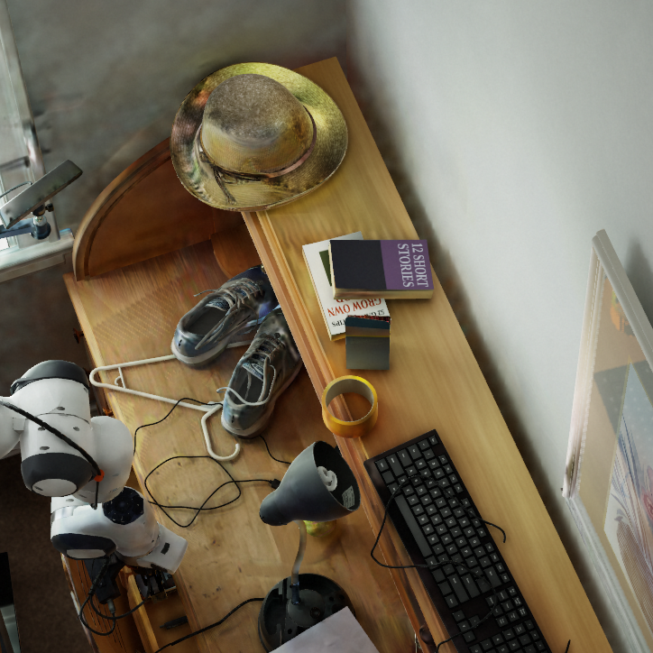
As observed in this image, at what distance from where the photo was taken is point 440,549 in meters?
3.736

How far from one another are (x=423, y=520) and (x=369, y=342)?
30.4 centimetres

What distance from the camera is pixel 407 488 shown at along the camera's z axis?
12.427ft

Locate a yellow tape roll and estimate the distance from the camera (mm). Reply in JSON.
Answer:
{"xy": [338, 383], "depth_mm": 3854}

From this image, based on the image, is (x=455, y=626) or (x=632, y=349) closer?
(x=632, y=349)

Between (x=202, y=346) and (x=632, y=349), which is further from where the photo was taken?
(x=202, y=346)

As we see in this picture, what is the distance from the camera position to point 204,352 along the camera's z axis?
4361 mm

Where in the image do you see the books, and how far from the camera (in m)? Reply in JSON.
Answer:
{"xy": [411, 273], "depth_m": 3.959}

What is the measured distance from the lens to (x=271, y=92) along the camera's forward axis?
403.2 cm

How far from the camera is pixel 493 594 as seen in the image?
369.7cm

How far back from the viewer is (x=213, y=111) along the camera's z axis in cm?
402.8

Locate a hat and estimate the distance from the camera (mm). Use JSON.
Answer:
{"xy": [234, 156], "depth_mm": 4029}

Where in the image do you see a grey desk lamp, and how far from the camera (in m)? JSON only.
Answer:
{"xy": [322, 467], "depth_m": 3.756}

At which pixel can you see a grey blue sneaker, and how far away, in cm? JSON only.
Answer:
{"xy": [247, 299], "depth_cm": 435.6}

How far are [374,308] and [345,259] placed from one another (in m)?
0.096

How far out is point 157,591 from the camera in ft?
13.702

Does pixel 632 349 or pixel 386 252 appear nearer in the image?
pixel 632 349

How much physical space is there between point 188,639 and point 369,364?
0.704 metres

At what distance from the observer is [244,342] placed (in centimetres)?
440.9

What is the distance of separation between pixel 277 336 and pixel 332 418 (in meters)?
0.555

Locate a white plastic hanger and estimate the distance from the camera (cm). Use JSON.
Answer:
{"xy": [131, 363], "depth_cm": 439.2}

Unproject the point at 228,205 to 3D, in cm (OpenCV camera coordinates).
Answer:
(-16.9, -21.0, 408.4)

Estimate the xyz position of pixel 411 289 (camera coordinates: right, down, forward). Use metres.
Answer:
(0.142, -0.062, 3.938)
